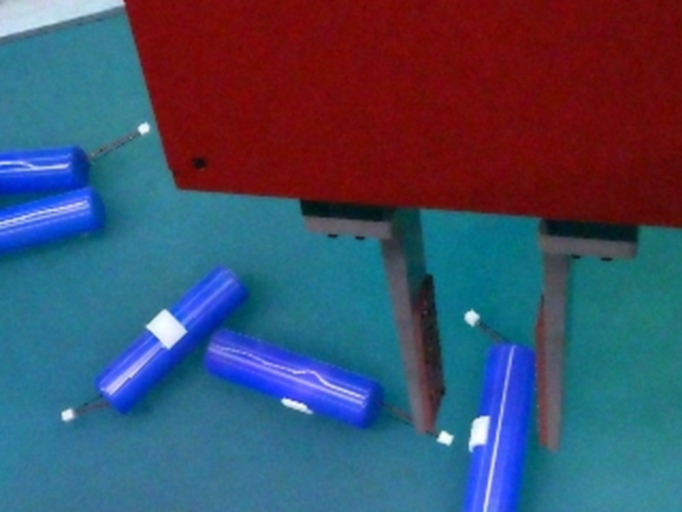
Q: Please report the distance between the lens and the stickered blue cylinder at (497,498). Tell me briefly.
A: 434 millimeters from the camera.
Q: Camera-to-point (472,109) range? Tell me briefly.
A: Maybe 317 millimeters.
Q: What is the depth value of point (314,161)? Tell me briefly.
A: I'd say 342 millimeters.
Q: How far is the stickered blue cylinder at (497,498) to point (39,150)? Tell me briefly.
A: 243 millimeters or so.
Q: How far away from the viewer does point (263,90) sit? Tell me briefly.
A: The camera is 330 millimeters from point (263,90).
Q: Which of these is closer to the viewer: point (350,158) or point (350,417)? Tell me briefly.
A: It's point (350,158).
Q: Depth order question: does point (246,3) come after point (39,150) going away from the camera? Write 1 for yes and 0 for no.
A: 0
